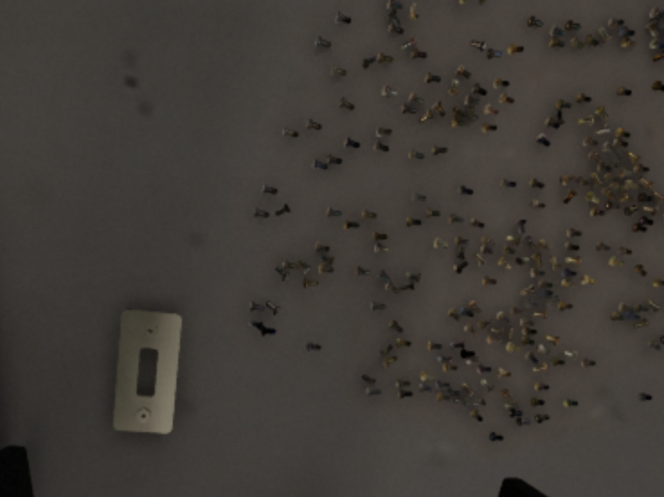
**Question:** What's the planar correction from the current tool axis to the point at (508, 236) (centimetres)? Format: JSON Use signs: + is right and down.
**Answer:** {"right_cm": 9.3, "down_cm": 0.0}

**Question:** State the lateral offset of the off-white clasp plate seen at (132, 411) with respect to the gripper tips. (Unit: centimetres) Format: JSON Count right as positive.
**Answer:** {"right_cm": -5.6}

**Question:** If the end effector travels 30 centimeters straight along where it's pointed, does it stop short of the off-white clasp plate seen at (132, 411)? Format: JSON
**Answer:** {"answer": false}

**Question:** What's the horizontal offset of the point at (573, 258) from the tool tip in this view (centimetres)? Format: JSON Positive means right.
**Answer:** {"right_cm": 12.1}

